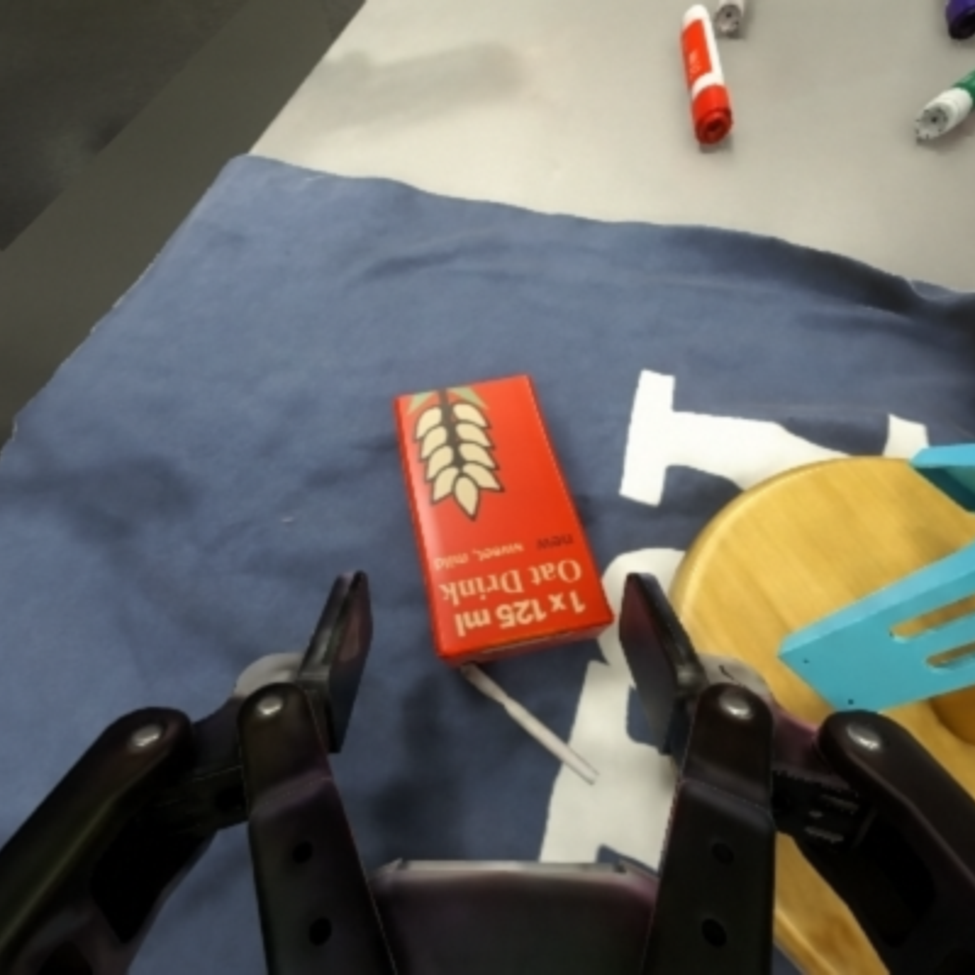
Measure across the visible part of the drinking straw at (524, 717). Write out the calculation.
Actual span ≈ 4.8 cm
Edges: (464, 665), (594, 779)
Span in pixels = sqrt((594 - 464)^2 + (779 - 665)^2) = 173 px
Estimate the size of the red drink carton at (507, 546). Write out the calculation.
Actual span ≈ 8.7 cm
Edges: (475, 384), (528, 651)
Span in pixels = sqrt((528 - 475)^2 + (651 - 384)^2) = 272 px
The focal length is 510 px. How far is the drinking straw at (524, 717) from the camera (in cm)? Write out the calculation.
Distance from the camera = focal length * actual span / span in pixels = 510 * 4.8 / 173 = 14.2 cm
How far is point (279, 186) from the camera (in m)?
0.267
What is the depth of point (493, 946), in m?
0.060
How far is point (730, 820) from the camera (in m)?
0.066
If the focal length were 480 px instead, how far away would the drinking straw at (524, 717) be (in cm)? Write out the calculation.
Distance from the camera = focal length * actual span / span in pixels = 480 * 4.8 / 173 = 13.3 cm
